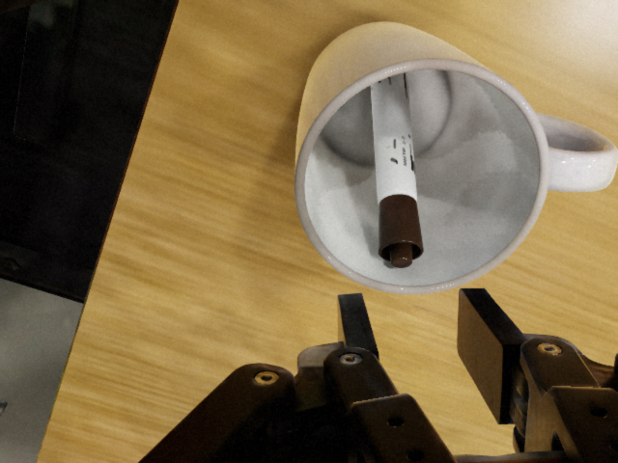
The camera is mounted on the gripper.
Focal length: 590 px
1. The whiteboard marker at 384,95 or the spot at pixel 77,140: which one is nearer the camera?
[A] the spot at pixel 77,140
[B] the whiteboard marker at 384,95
B
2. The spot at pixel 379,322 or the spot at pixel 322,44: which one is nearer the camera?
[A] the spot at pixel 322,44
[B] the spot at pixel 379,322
A
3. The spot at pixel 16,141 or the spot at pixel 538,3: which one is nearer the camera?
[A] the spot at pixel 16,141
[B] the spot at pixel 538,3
B
